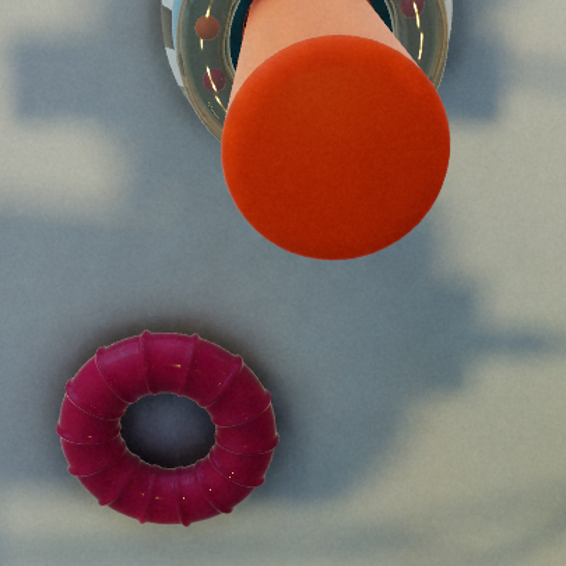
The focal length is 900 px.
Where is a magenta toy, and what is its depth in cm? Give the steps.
Position in the image: (193, 495)
Endpoints: (58, 419), (279, 438)
Size in pixels = √((279 − 58)² + (438 − 419)²) = 222 px
Actual size ≈ 9.4 cm
Depth = focal length × actual size ÷ size in pixels = 900 × 9.4 ÷ 222 = 38.1 cm
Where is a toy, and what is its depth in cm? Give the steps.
Position in the image: (371, 119)
Endpoints: (230, 95), (449, 140)
Size in pixels = √((449 − 230)² + (140 − 95)²) = 224 px
Actual size ≈ 3.9 cm
Depth = focal length × actual size ÷ size in pixels = 900 × 3.9 ÷ 224 = 15.7 cm
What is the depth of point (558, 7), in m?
0.330
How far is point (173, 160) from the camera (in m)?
0.356
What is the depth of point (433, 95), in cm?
15.4
